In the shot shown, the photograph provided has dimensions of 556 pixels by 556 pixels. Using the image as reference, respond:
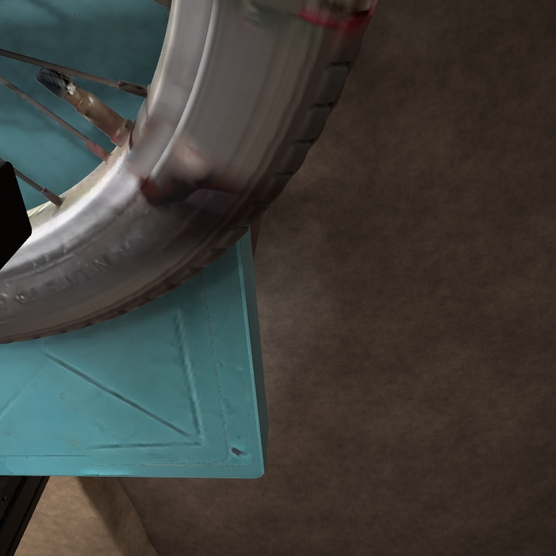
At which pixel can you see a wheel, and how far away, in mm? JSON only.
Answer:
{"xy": [163, 215], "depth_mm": 194}

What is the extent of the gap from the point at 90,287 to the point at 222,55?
114 mm

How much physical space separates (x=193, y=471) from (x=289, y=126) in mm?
283

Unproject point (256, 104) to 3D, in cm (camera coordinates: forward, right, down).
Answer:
(15.9, -0.6, -5.2)

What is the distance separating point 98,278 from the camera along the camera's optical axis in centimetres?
21.8

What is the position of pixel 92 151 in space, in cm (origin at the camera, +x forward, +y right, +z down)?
(20.0, -7.0, -4.8)

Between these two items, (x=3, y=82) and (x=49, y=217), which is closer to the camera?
(x=3, y=82)

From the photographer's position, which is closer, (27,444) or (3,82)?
(3,82)

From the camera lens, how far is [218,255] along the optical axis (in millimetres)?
217

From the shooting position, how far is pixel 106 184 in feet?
0.641

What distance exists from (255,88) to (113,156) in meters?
0.069

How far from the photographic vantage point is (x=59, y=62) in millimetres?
218

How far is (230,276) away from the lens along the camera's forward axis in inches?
10.84

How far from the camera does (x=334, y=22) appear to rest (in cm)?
14.4

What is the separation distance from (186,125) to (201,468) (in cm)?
26.9

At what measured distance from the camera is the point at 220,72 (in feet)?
0.516

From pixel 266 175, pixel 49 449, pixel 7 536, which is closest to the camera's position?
pixel 266 175

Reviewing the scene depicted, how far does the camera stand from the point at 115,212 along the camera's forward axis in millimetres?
203
